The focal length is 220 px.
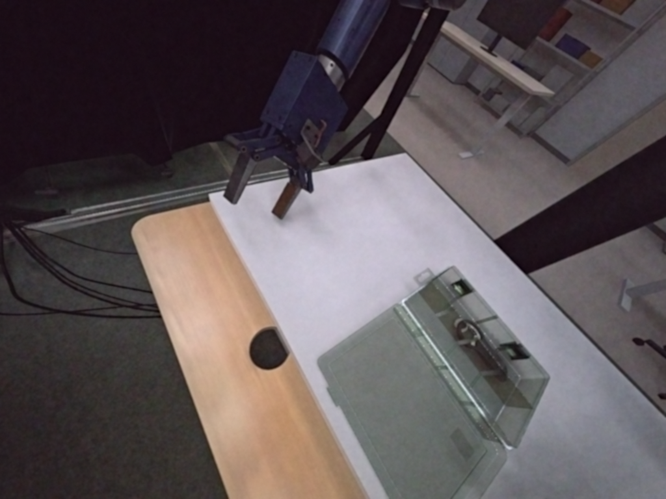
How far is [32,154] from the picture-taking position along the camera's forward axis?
0.785 metres

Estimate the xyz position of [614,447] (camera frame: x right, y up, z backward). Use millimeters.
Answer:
(417, -295, -324)

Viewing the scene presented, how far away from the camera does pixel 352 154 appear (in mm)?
1768

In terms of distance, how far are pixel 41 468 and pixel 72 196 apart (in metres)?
0.945

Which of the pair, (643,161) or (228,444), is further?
(643,161)

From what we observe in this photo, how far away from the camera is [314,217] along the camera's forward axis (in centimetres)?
37.9

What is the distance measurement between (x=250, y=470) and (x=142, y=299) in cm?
87.7

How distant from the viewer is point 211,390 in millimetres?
238

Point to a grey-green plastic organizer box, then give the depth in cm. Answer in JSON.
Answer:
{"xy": [421, 385], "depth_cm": 26.9}

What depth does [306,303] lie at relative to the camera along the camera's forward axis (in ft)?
0.975

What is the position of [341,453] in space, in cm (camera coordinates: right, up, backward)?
(0.9, -22.8, -24.3)

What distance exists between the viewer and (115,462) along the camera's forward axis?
604mm

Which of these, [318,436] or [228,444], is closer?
[228,444]

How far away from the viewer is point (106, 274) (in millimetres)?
825

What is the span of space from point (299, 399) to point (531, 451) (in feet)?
1.026

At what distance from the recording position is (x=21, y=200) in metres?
0.866

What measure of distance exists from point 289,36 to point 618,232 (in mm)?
1323
